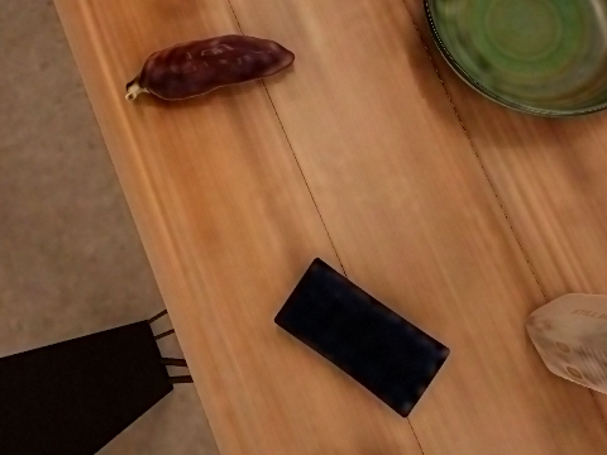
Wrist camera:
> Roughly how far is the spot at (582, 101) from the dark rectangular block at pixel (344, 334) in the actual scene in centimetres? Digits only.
27.5
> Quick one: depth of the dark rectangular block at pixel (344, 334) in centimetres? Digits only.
30.8
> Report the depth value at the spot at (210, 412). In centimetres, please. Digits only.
32.9
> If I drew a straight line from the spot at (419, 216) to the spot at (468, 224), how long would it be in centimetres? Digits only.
4.3
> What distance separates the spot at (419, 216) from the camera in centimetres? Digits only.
34.6
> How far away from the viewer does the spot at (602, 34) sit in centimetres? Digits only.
35.0
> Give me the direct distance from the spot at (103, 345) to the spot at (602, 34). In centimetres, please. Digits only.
70.2
